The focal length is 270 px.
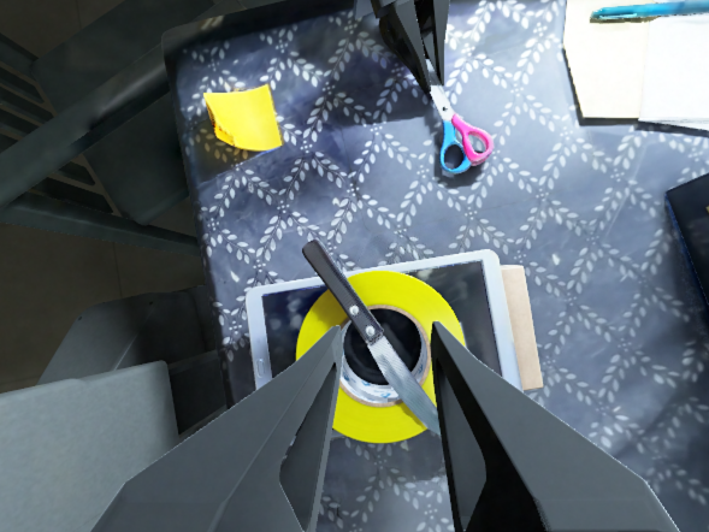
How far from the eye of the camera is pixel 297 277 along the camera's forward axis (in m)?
0.327

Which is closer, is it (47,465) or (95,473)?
(47,465)

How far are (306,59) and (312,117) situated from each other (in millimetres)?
69

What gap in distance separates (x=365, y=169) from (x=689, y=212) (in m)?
0.348

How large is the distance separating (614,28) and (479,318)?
0.363m

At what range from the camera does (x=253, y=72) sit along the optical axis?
355 mm

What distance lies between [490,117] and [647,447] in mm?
402

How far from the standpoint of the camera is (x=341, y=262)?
32.2 centimetres

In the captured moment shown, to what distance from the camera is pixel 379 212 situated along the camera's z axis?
31.8 centimetres

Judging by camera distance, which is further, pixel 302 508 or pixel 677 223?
pixel 677 223

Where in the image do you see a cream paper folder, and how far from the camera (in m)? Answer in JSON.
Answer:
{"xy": [606, 93], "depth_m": 0.269}

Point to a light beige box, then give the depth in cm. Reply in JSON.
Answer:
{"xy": [520, 320], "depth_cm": 24.3}

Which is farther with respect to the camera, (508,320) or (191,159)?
(191,159)

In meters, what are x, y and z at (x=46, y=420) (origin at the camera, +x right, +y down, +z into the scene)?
(-0.327, 0.173, 0.348)

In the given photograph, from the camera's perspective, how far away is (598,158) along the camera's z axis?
10.70 inches

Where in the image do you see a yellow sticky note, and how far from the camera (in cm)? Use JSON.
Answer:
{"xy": [243, 110], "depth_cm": 34.8}

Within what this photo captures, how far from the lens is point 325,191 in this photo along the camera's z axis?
330 millimetres

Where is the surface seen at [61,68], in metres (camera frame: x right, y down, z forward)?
(-0.655, -0.455, 0.772)

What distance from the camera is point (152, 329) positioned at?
719mm

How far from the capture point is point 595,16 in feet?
0.899
